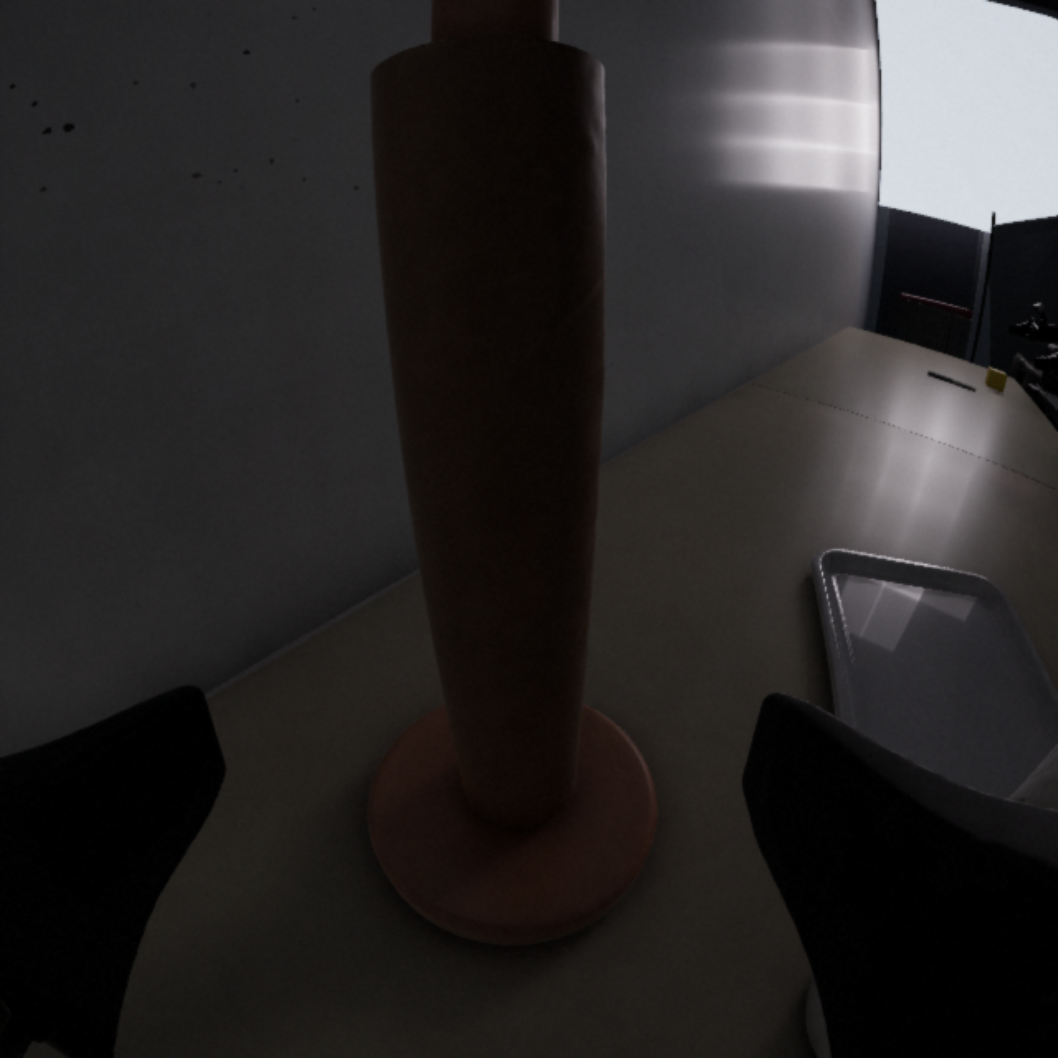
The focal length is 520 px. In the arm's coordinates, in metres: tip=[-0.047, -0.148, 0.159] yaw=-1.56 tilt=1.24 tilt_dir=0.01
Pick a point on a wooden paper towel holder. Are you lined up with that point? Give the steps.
Wooden paper towel holder: pixel (462, 865)
Where the gripper would land, going straight down: (503, 934)
Error right in the image ≈ -0.017 m
Error up in the image ≈ 0.028 m
Image right, in the arm's axes = (cos(yaw), sin(yaw)) = (cos(-1.56), sin(-1.56)) = (0.011, -1.000)
Image up, in the arm's axes = (-sin(yaw), cos(yaw)) = (1.000, 0.011)
Move = error right · image right + error up · image up = -0.017 · (0.011, -1.000) + 0.028 · (1.000, 0.011) = (0.028, 0.017) m
Goal = tip + move = (-0.047, -0.148) + (0.028, 0.017) = (-0.019, -0.131) m
Distance to move = √(0.028² + 0.017²) = 0.033 m
Lined up (within 0.02 m)? 0.033 ≥ 0.02, so no
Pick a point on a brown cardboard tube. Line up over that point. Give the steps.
Brown cardboard tube: pixel (511, 271)
Where the gripper would land, going straight down: (503, 934)
Error right in the image ≈ 0.009 m
Error up in the image ≈ 0.047 m
Image right, in the arm's axes = (cos(yaw), sin(yaw)) = (cos(-1.56), sin(-1.56)) = (0.011, -1.000)
Image up, in the arm's axes = (-sin(yaw), cos(yaw)) = (1.000, 0.011)
Move = error right · image right + error up · image up = 0.009 · (0.011, -1.000) + 0.047 · (1.000, 0.011) = (0.047, -0.008) m
Goal = tip + move = (-0.047, -0.148) + (0.047, -0.008) = (0.000, -0.156) m
Distance to move = √(0.047² + (-0.008)²) = 0.048 m
Lined up already (within 0.02 m)? 0.048 ≥ 0.02, so no
